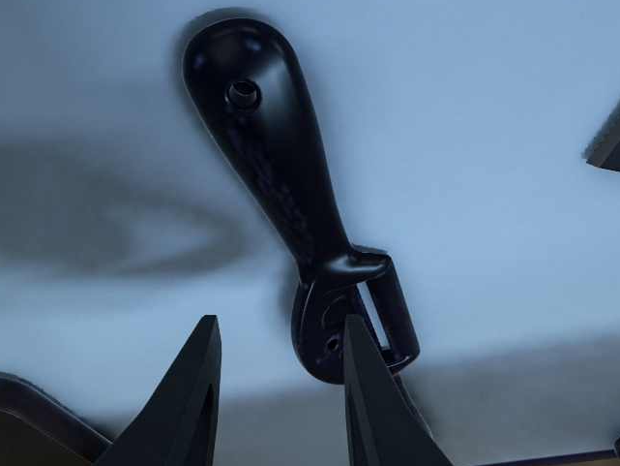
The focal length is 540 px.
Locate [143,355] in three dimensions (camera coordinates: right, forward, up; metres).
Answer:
(-0.061, 0.196, -0.045)

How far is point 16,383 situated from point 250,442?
0.10 metres

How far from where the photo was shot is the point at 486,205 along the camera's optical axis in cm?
14.6

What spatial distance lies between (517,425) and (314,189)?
16.4cm

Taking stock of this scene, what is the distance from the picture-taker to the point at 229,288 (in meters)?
0.17

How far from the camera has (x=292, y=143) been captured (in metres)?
0.12

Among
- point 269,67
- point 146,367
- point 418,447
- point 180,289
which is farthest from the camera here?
point 146,367

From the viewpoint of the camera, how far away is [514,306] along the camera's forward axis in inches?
6.94

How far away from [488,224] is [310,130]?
0.203 feet

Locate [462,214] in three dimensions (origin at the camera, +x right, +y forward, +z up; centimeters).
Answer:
(4.2, 14.8, 0.5)

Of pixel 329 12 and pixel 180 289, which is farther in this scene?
pixel 180 289

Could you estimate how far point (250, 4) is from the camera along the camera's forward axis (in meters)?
0.11

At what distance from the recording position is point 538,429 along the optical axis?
23.6 centimetres

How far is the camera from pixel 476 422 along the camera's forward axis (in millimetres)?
232

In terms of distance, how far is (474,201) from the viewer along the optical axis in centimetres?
14.5

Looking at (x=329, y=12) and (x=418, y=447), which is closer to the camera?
(x=418, y=447)

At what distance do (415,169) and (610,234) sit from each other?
0.206 feet

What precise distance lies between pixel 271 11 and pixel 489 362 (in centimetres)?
14.9

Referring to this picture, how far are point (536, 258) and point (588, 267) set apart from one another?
0.057 feet

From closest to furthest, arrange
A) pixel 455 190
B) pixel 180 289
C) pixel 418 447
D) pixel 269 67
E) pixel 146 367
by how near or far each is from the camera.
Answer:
pixel 418 447, pixel 269 67, pixel 455 190, pixel 180 289, pixel 146 367

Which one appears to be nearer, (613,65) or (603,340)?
(613,65)

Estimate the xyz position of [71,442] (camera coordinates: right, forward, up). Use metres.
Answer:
(-0.097, 0.219, -0.085)

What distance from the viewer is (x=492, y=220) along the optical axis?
0.491ft
